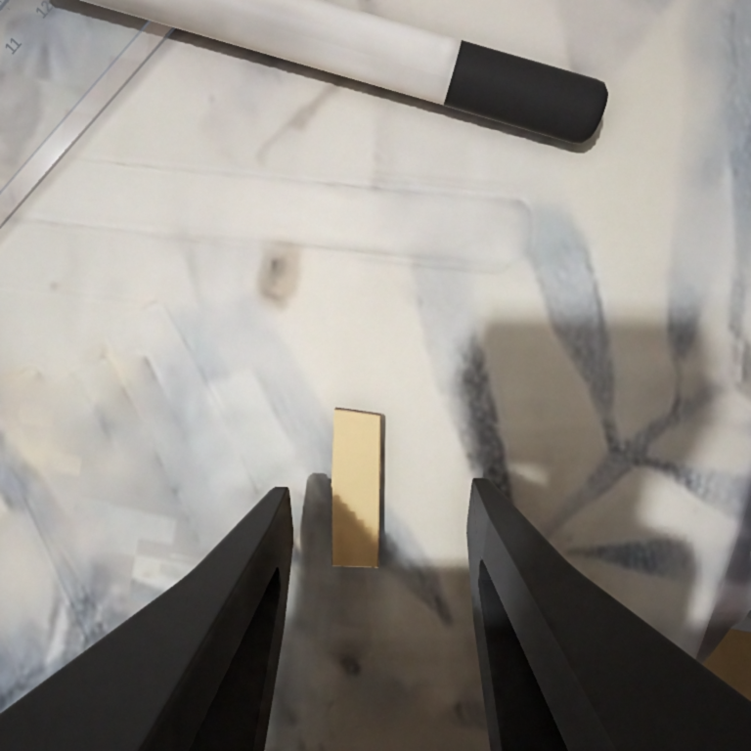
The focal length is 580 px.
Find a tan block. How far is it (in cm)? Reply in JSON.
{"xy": [356, 457], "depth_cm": 12.3}
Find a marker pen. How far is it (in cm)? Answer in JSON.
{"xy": [318, 42], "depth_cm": 11.1}
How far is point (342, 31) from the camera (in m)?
0.11
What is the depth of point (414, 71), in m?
0.11
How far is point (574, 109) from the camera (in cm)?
11.2
